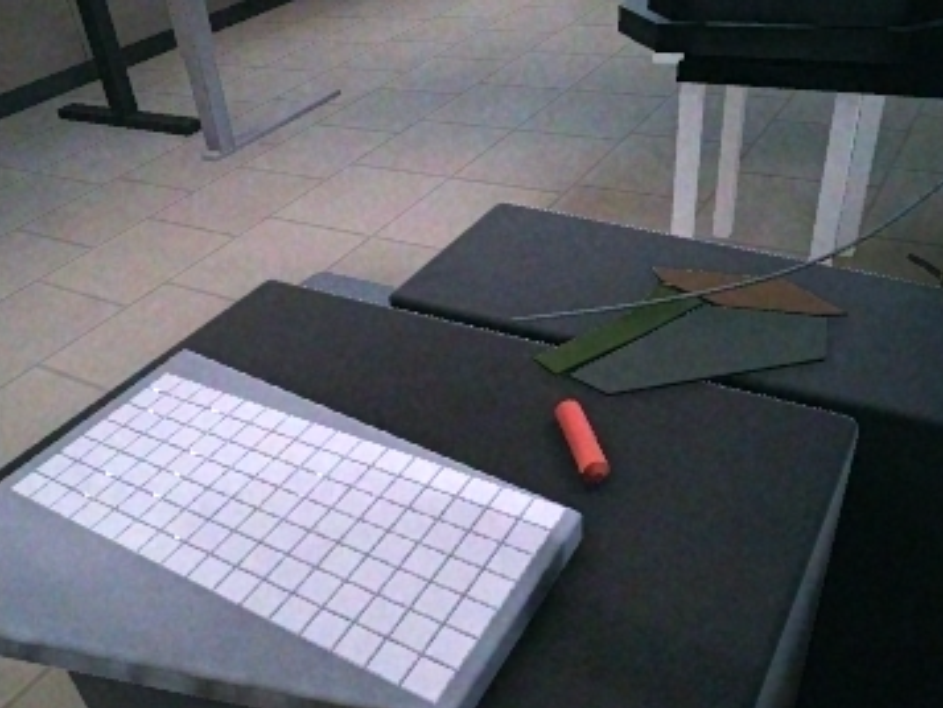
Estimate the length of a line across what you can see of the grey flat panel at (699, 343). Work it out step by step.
Actual size ≈ 16.1 cm
Edges: (597, 360), (826, 323)
Apparent size = √((826 - 597)² + (360 - 323)²) = 232 px
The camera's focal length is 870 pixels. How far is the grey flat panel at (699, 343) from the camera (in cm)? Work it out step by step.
Depth = focal length · actual size / apparent size = 870 · 16.1 / 232 = 60.4 cm
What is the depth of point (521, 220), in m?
0.794
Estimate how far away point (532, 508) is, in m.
0.462
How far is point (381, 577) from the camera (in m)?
0.435
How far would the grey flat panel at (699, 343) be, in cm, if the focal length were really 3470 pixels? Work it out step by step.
Depth = focal length · actual size / apparent size = 3470 · 16.1 / 232 = 240.8 cm
